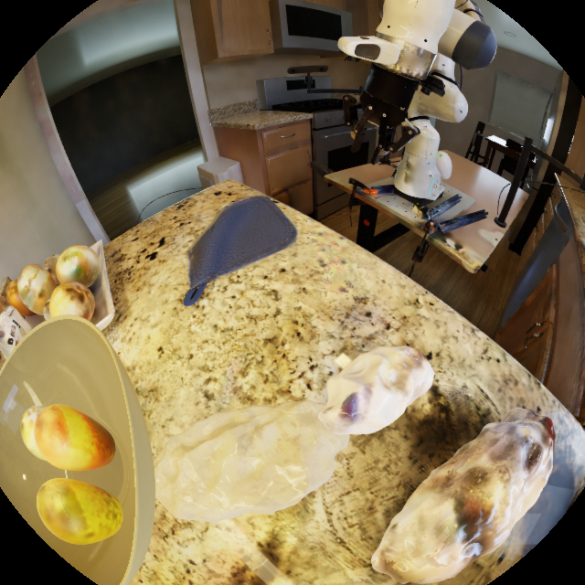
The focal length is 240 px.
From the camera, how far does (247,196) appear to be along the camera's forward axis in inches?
19.48

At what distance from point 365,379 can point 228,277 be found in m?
0.23

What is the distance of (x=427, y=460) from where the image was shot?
16.5cm

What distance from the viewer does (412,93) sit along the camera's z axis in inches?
9.03

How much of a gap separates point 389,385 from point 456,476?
98mm

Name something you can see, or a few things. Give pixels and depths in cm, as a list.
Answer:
- yellow fruit (111, 497): 12.6 cm

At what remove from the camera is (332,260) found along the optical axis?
34.3 cm

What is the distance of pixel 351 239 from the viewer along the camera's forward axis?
5.913 ft

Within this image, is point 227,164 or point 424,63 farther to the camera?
point 227,164

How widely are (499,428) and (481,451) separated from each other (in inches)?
1.22

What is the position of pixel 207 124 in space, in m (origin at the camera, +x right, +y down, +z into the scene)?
(-0.655, -1.286, 1.467)

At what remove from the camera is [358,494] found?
155mm

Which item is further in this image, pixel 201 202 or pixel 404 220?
pixel 404 220

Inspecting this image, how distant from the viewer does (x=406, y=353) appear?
19.9 cm

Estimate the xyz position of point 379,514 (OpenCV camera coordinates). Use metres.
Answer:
(0.077, 0.195, 0.139)

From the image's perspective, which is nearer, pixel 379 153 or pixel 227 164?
pixel 379 153

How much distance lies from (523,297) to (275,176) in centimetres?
164.5

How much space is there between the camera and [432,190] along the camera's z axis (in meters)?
0.70
